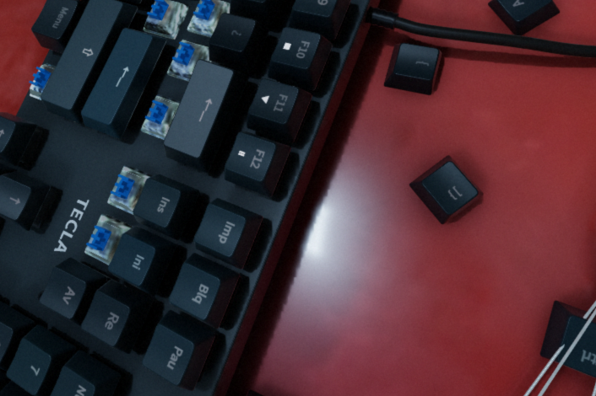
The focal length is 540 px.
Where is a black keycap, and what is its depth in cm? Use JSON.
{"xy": [421, 60], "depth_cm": 20.0}
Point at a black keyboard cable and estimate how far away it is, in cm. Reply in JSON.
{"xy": [555, 46], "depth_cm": 18.5}
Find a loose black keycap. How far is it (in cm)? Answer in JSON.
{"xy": [530, 11], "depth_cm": 19.4}
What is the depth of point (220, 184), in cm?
19.1
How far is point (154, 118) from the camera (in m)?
0.200
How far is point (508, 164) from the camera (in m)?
0.190
